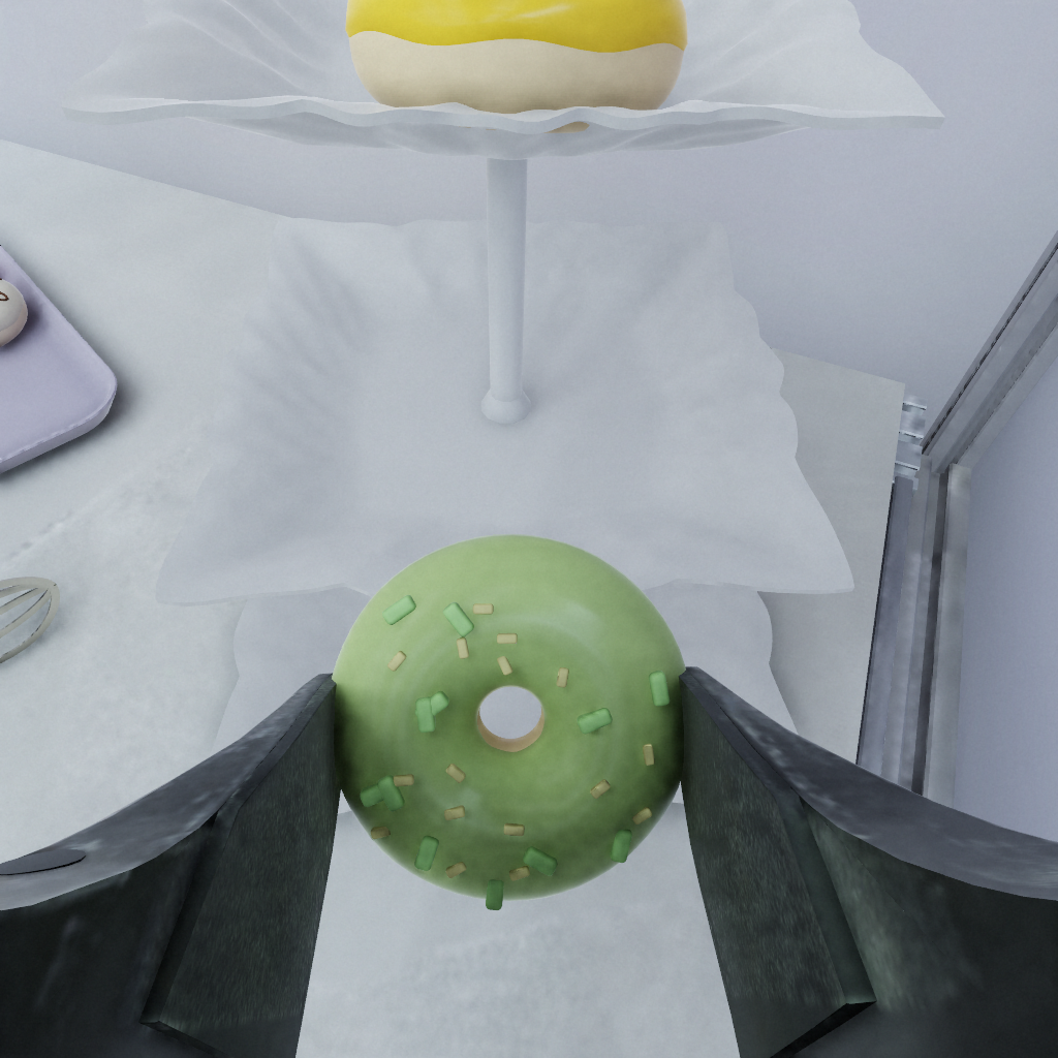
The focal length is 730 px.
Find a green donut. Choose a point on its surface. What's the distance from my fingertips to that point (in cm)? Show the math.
Where the fingertips would meet: at (509, 668), depth ≈ 14.0 cm
Green donut: at (527, 616), depth ≈ 12.8 cm
Forward = object depth - fingertip depth = 12.8 - 14.0 = -1.2 cm
Right of the fingertips ≈ 0.3 cm
Down from the fingertips ≈ -1.1 cm
Straight-line distance = √(forward² + right² + down²) = √((-1.2)² + 0.3² + (-1.1)²) = 1.7 cm
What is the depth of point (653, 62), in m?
0.131
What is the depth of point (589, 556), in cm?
13.7
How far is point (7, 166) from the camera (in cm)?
62.7
